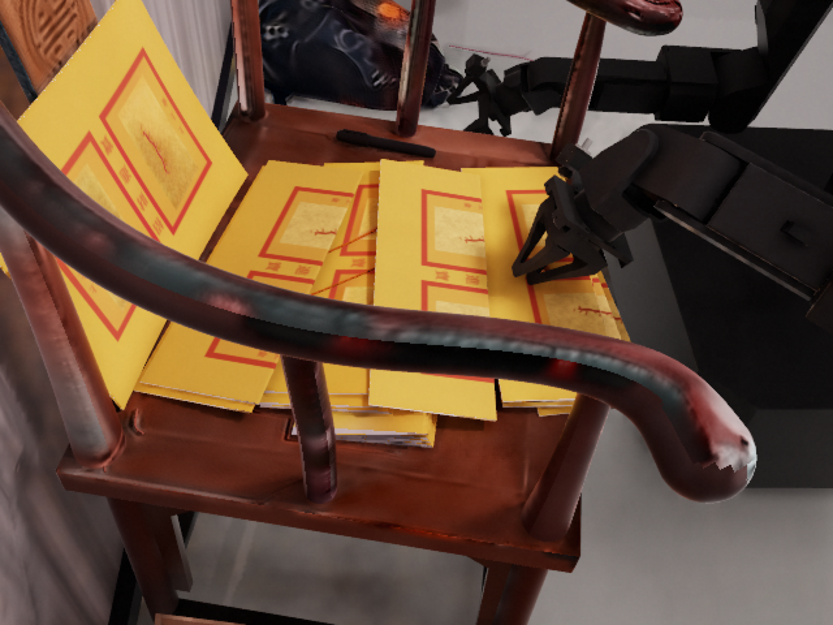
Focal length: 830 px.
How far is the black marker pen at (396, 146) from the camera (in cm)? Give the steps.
Actual span ~ 8.4 cm
Edge pixels: (368, 141), (435, 153)
Span in the image = sqrt((435 - 368)**2 + (153 - 141)**2) = 68 px
Distance from the camera = focal length * actual span / span in the image = 830 * 8.4 / 68 = 102.5 cm
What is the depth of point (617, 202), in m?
0.757
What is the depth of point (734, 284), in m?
1.211
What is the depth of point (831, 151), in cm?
144.0
